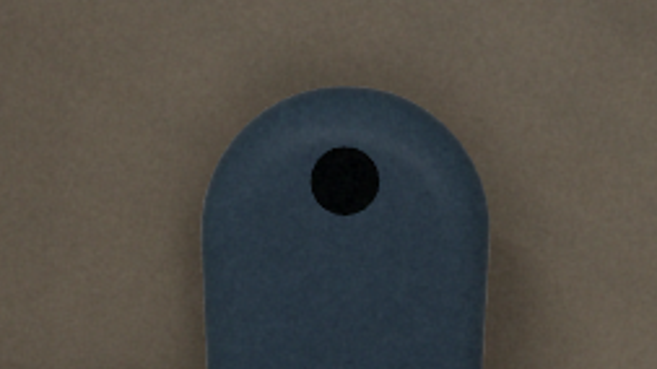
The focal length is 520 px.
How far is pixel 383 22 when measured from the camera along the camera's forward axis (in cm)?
7.7

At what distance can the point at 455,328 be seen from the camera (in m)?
0.050

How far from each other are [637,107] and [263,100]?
0.056 metres

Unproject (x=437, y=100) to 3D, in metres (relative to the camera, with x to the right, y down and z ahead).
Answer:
(0.016, -0.012, 0.078)

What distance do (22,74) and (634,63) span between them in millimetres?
90

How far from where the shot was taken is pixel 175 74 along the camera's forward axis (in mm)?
79

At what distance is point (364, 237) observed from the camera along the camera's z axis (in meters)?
0.049

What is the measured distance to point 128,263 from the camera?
0.270 ft

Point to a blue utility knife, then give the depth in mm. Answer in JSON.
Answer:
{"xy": [323, 344], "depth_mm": 50}

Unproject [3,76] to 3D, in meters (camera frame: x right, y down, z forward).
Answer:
(-0.047, -0.016, 0.080)

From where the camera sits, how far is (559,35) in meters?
0.076

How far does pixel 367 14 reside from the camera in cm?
7.7

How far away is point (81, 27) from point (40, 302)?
0.043 m

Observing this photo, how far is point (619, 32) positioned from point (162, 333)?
0.083m

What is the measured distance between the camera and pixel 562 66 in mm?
77
